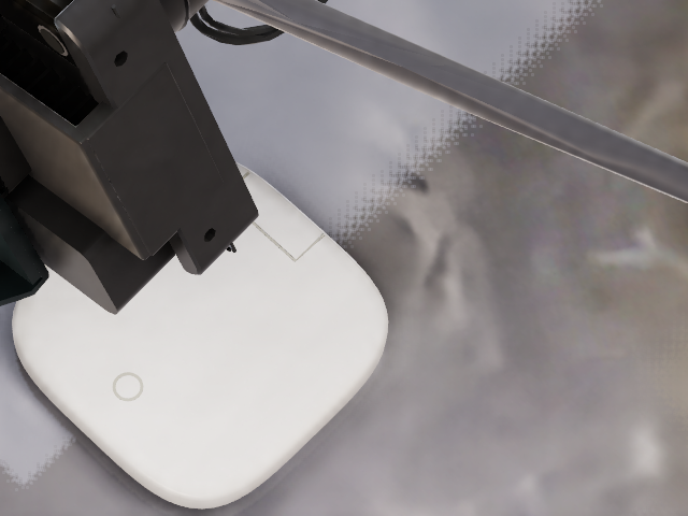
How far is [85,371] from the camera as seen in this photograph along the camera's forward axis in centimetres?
55.0

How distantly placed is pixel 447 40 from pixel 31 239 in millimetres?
212

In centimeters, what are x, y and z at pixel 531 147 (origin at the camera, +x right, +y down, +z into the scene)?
(4.3, -2.5, 58.8)

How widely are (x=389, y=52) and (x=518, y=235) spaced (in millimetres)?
285

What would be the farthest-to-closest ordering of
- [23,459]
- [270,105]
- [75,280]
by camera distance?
[270,105] > [23,459] > [75,280]

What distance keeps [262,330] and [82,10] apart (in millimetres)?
213

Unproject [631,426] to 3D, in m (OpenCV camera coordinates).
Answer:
(0.062, 0.037, 0.563)

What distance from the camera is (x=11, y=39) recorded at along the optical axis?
15.92 inches

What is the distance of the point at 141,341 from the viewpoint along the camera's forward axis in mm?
553

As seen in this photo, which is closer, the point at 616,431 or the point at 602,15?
the point at 616,431

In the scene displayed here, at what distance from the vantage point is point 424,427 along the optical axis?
1.836 feet

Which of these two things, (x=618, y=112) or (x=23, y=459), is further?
(x=618, y=112)

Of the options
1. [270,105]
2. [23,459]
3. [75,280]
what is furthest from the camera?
[270,105]

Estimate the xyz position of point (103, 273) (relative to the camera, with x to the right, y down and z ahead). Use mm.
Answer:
(-36, 2, 390)

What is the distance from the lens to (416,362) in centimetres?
56.6

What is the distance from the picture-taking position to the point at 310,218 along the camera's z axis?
57.8 cm

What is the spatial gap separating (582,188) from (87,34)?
0.824 feet

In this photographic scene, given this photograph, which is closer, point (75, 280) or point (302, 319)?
point (75, 280)

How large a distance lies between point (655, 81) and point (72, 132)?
0.261 metres

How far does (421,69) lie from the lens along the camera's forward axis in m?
0.296

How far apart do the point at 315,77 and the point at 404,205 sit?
3.7 centimetres

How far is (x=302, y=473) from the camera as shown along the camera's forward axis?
0.554 meters

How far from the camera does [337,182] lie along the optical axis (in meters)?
0.582
